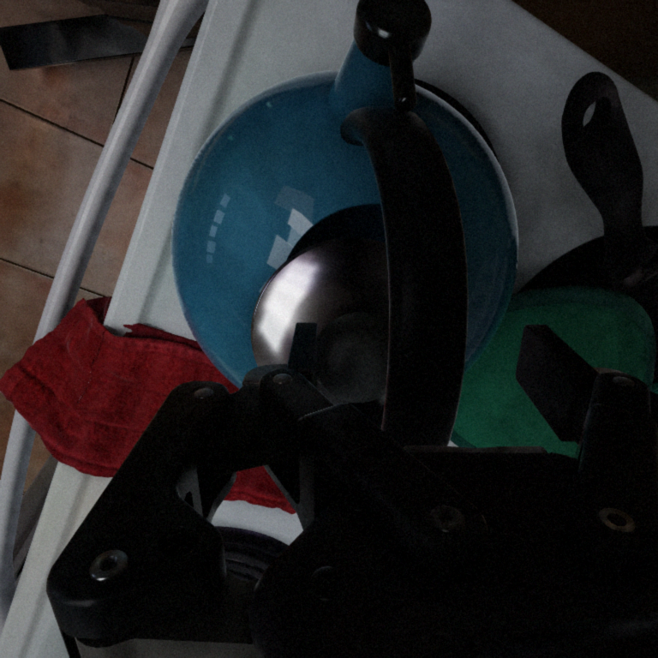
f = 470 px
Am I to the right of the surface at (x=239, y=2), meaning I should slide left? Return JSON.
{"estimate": true}
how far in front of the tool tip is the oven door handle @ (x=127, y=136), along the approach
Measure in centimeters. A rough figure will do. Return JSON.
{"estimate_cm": 22}
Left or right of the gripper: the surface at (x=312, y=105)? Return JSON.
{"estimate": "left"}
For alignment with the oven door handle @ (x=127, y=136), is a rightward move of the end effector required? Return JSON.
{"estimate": false}
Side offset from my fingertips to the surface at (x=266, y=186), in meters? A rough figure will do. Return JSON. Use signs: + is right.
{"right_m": -0.06}
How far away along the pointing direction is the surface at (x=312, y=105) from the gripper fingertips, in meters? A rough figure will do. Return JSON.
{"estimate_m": 0.08}
